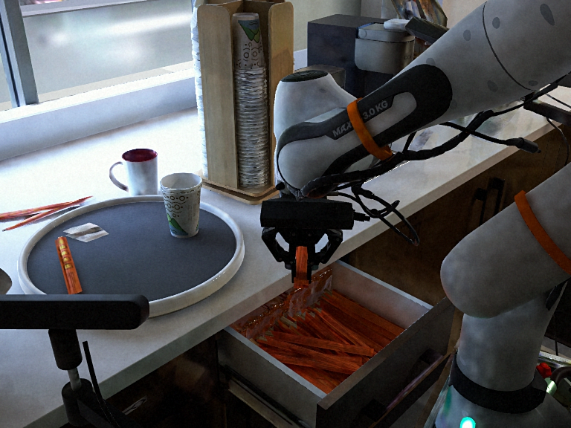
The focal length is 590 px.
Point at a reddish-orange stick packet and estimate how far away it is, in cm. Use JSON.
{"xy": [357, 351], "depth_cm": 117.2}
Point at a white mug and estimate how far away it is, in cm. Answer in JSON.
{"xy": [138, 180], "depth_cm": 145.0}
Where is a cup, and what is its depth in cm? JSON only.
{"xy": [244, 26], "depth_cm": 129.2}
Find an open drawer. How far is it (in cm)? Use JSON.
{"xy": [286, 400], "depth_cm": 107.0}
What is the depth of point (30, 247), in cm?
122.7
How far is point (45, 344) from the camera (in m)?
1.001
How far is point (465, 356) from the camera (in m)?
0.854
